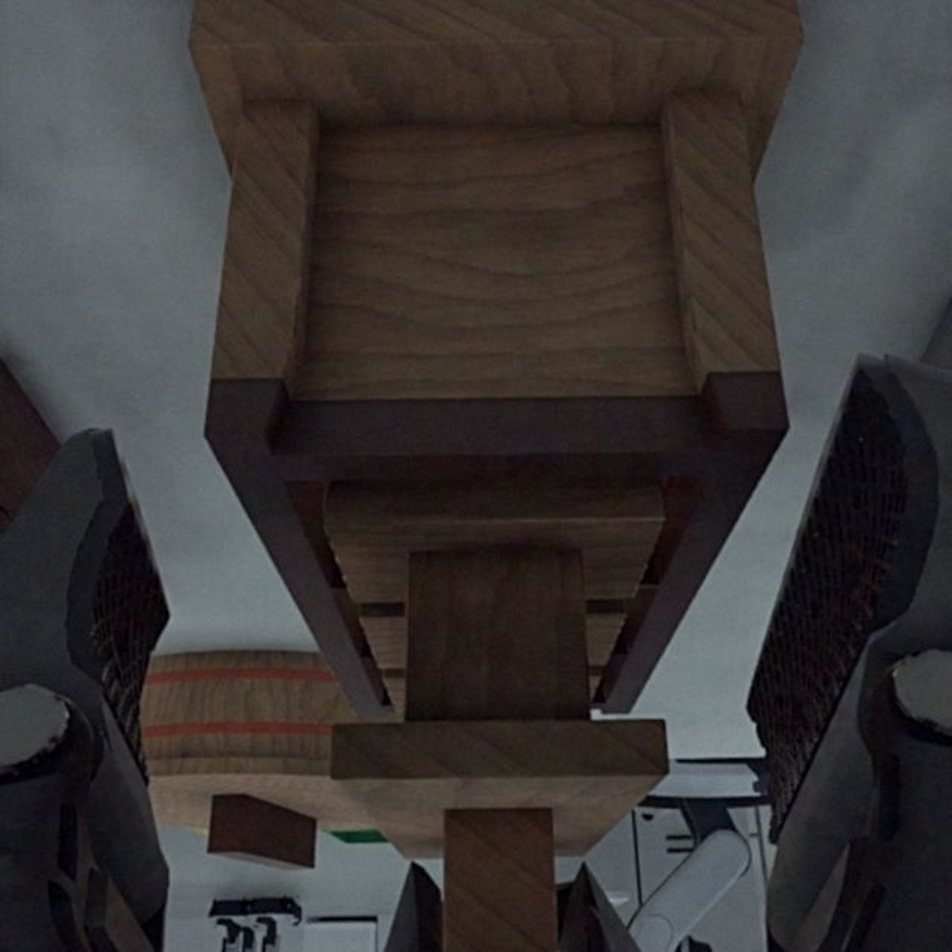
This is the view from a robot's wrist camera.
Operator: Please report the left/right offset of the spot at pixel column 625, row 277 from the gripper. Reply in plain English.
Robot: Roughly 18 mm right.
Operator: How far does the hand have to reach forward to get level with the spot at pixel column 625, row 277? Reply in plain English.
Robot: Looks like 5 mm.
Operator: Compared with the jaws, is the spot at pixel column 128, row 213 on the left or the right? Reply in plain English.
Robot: Left, that's it.
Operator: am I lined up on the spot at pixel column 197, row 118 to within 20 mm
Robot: No
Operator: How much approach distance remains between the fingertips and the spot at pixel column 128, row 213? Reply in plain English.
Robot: Estimated 47 mm.
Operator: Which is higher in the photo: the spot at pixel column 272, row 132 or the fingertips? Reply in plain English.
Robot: In the photo, the spot at pixel column 272, row 132 appears higher than the fingertips.
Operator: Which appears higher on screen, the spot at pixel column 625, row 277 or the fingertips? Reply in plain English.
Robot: In the photo, the spot at pixel column 625, row 277 appears higher than the fingertips.
